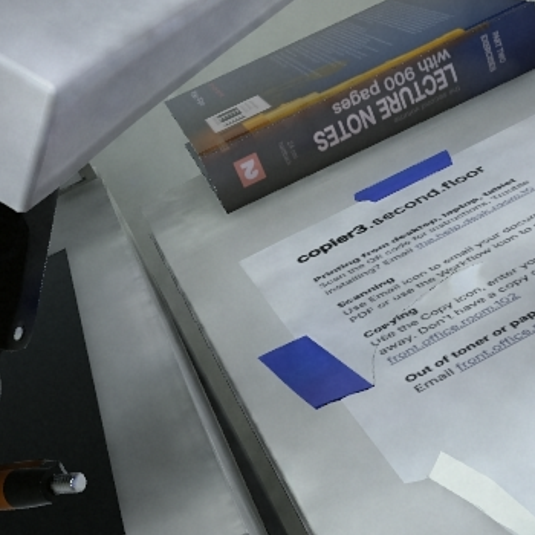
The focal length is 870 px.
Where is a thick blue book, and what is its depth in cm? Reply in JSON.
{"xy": [271, 119], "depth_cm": 55.3}
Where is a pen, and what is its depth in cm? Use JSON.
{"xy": [9, 483], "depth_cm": 25.3}
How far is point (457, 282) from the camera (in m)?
0.39
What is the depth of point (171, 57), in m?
0.15
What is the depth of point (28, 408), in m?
0.40
